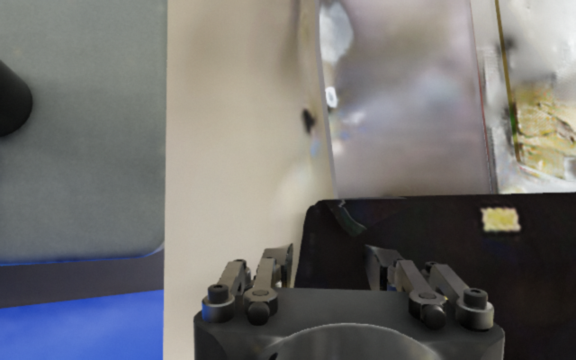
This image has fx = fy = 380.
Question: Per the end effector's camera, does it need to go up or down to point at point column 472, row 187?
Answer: Up in the wrist-cam view.

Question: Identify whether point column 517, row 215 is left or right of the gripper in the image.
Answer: Right, I think.

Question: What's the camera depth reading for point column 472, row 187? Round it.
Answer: Looks like 28 cm.

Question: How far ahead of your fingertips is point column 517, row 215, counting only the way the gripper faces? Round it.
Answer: Looks like 3 cm.

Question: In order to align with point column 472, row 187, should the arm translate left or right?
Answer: For point column 472, row 187, it's right.

